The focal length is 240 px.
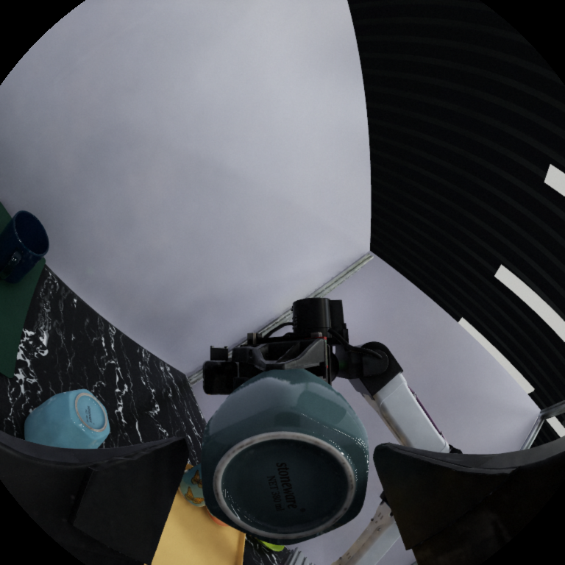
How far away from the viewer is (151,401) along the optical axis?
0.463 metres

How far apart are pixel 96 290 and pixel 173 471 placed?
57.7 cm

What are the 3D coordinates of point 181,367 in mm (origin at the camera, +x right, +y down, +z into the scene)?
(-392, 330, 823)

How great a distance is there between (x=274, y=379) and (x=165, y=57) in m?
0.531

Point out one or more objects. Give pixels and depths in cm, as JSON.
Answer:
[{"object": "dark blue mug", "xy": [29, 242], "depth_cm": 23.9}]

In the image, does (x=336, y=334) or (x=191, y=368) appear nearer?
(x=336, y=334)

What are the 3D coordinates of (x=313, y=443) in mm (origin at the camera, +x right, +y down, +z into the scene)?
(10, 50, 61)

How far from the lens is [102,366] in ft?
1.208

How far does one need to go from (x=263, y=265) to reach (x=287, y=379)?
2.165 ft

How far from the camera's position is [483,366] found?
624 mm

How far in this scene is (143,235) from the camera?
46.9 centimetres

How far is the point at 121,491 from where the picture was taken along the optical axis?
0.121ft

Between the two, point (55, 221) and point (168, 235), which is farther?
point (168, 235)

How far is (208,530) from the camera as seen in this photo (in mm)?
256

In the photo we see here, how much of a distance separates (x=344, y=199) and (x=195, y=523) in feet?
3.168

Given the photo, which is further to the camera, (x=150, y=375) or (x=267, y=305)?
(x=267, y=305)

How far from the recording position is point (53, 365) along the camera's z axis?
0.766ft

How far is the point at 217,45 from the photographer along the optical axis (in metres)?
0.289
